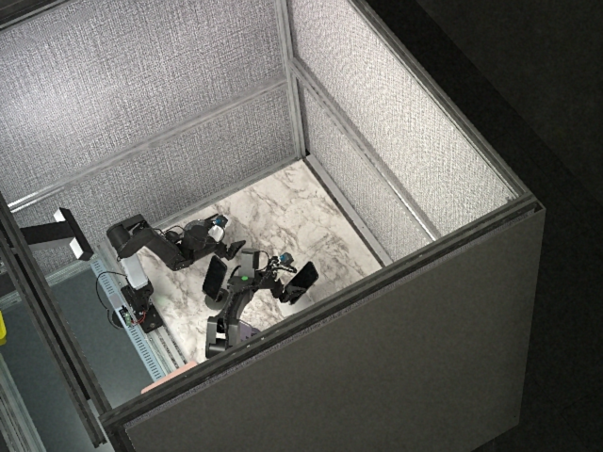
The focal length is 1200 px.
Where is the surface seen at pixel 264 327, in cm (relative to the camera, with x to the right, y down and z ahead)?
(-12.0, 32.6, 388.2)

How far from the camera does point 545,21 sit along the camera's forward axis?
467.5 centimetres

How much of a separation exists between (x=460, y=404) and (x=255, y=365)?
0.926 meters

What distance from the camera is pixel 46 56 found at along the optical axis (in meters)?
3.427

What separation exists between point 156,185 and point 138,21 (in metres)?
0.739

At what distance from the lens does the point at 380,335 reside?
281.3 cm

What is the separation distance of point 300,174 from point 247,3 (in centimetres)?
76.3

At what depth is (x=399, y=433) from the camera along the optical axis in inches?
129.28

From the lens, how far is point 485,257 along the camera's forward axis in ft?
9.176

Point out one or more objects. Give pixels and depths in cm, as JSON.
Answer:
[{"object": "black phone", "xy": [216, 279], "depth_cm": 385.8}]

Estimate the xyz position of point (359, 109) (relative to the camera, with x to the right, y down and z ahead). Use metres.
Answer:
(0.174, -0.348, 3.609)

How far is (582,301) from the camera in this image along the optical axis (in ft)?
15.429

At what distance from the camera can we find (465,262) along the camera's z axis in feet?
9.071

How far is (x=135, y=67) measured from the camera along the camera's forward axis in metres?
3.632

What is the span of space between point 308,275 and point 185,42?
819 millimetres

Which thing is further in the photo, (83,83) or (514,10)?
(514,10)

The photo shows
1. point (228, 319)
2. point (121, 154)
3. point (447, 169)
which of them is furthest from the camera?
point (121, 154)

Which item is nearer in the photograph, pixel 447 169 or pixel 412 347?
pixel 412 347
